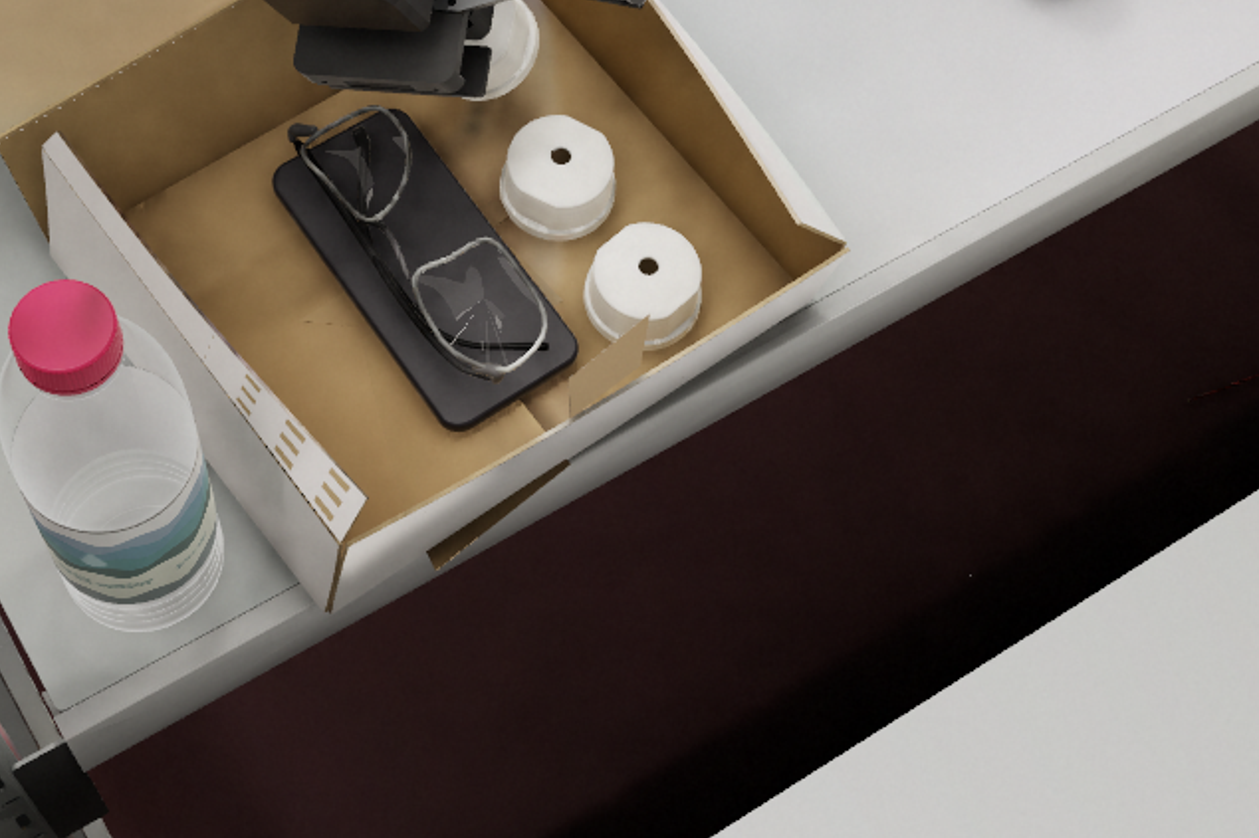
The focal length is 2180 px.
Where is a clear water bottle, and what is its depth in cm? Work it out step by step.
Position in the image: (137, 482)
Edges: (28, 509), (201, 451)
Size in pixels = sqrt((201 - 28)^2 + (509 - 451)^2) = 182 px
Actual size: about 6.0 cm
Depth = focal length * actual size / size in pixels = 2180 * 6.0 / 182 = 71.9 cm
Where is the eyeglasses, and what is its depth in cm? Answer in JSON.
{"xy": [472, 292], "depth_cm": 89.0}
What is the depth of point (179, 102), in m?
0.912
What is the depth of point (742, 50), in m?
1.008
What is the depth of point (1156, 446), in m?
1.769
